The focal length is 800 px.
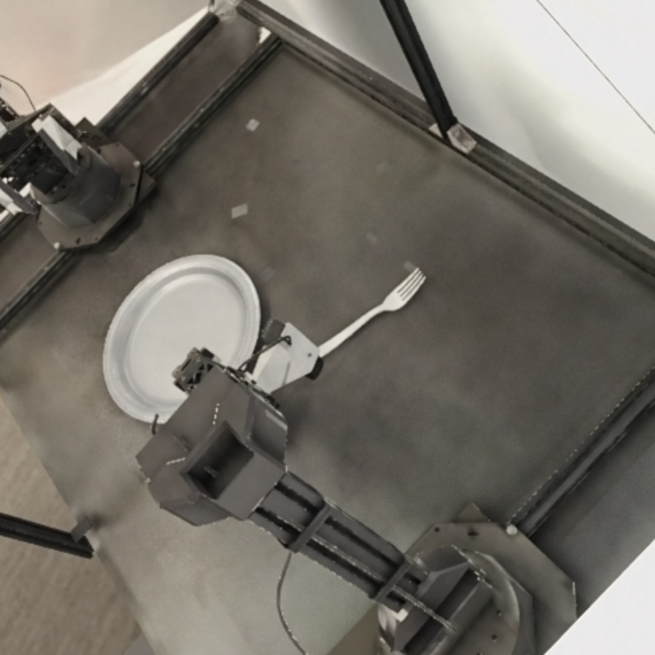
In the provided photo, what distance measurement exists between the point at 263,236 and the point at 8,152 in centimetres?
37.2

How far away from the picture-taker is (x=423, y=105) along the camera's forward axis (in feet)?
3.868

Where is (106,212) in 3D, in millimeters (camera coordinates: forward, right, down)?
(1318, -364, -189)

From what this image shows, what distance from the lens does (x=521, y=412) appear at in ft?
3.058

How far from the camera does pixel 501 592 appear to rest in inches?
29.98

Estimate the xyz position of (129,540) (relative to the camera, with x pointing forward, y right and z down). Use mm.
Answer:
(1078, -265, 284)

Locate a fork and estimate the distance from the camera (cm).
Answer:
[395, 298], 105.8 cm

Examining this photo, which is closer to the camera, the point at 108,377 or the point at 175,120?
the point at 108,377

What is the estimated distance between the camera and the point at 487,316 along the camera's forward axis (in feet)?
3.277

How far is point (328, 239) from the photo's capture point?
1149 mm

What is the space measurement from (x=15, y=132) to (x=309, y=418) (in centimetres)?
52.1

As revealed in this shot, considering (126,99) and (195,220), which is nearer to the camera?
(195,220)

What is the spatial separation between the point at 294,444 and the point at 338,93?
56.9cm

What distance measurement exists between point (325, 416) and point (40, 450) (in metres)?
0.467

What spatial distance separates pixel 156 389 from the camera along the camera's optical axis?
116.2 centimetres

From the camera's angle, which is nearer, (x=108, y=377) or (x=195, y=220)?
(x=108, y=377)

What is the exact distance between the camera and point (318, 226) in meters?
1.166

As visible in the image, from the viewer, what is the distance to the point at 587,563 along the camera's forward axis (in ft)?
2.755
